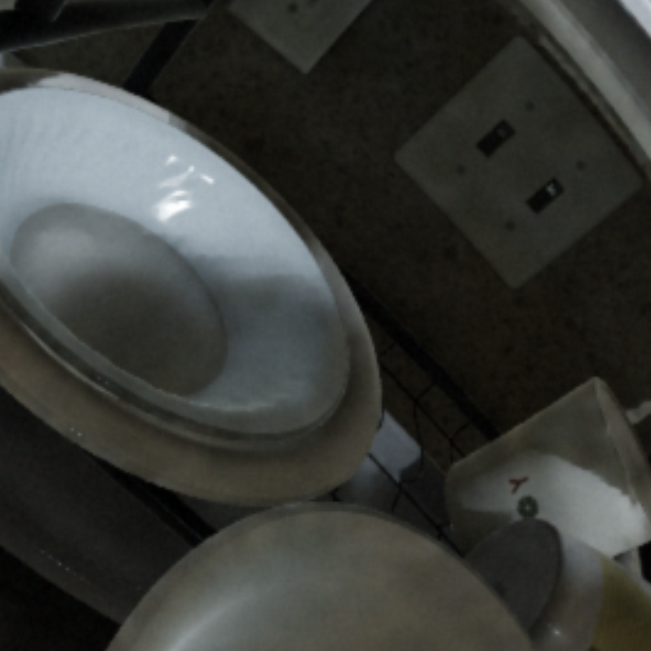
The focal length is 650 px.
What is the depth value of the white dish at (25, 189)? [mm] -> I'd estimate 243 mm.
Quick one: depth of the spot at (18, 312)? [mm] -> I'd say 162 mm.
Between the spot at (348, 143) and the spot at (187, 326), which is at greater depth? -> The spot at (348, 143) is farther.
